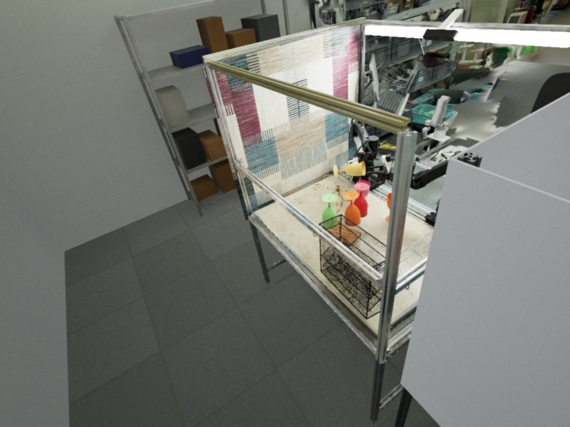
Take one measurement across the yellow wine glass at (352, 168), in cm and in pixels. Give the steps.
Real span ≈ 18.2 cm
Opposite edges: (333, 170), (365, 168)
Span in the image = sqrt((365 - 333)^2 + (170 - 168)^2) = 32 px
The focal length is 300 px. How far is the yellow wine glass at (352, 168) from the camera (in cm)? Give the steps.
Depth = focal length * real span / span in the image = 300 * 18.2 / 32 = 170.6 cm
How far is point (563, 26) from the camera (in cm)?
110.8
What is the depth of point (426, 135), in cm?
225.8
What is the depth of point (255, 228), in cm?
215.7
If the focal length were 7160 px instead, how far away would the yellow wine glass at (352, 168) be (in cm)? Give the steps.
Depth = focal length * real span / span in the image = 7160 * 18.2 / 32 = 4072.2 cm
